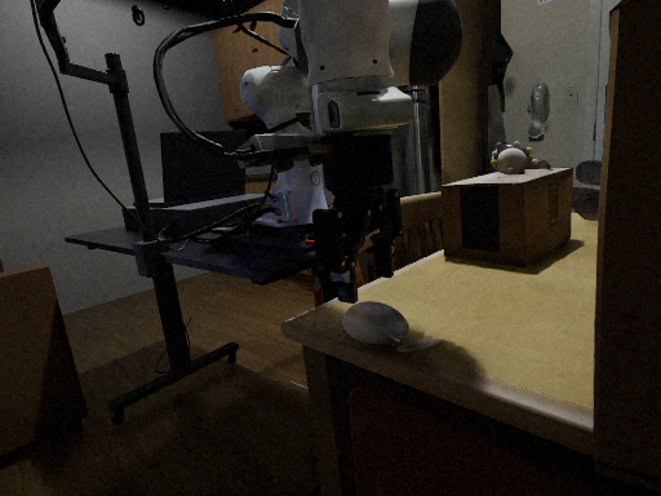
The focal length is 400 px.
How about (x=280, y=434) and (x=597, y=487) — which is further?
(x=280, y=434)

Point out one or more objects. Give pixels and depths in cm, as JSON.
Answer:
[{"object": "small brown cardboard box", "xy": [486, 227], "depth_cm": 70.4}]

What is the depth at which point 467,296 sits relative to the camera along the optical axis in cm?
56.9

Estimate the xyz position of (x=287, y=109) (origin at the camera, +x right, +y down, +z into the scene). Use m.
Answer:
(-0.104, -0.333, 0.964)

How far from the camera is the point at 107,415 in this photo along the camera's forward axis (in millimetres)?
1733

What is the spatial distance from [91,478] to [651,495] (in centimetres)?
162.3

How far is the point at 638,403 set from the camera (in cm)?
23.3

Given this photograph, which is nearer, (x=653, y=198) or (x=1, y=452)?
(x=653, y=198)

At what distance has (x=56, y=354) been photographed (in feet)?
5.02

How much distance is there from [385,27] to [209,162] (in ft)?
3.70

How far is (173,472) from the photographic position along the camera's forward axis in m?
1.37

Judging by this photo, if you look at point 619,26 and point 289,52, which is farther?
point 289,52

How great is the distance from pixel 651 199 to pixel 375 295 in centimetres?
42.7

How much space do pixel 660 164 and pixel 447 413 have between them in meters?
0.31

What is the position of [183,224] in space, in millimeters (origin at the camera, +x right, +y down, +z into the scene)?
(-447, -73, 1224)

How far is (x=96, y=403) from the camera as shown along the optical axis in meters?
1.83

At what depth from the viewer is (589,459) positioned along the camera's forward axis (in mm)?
345

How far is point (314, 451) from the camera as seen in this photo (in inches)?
54.90
